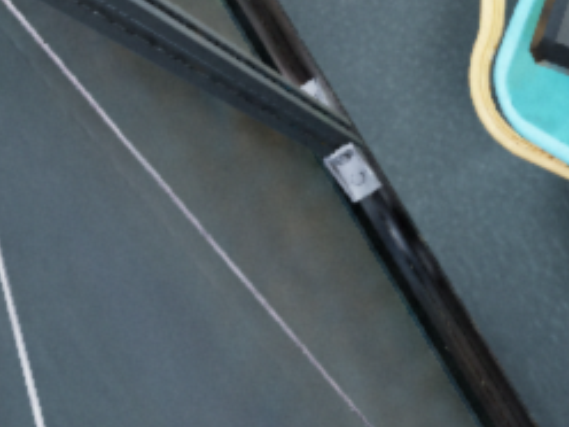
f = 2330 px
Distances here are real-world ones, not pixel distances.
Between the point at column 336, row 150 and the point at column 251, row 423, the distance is 0.58 m.
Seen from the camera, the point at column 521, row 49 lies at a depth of 1.24 m.
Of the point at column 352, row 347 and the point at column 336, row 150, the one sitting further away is the point at column 336, row 150.
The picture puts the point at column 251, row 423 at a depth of 0.78 m.
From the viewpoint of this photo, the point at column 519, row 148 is 1.23 m away.
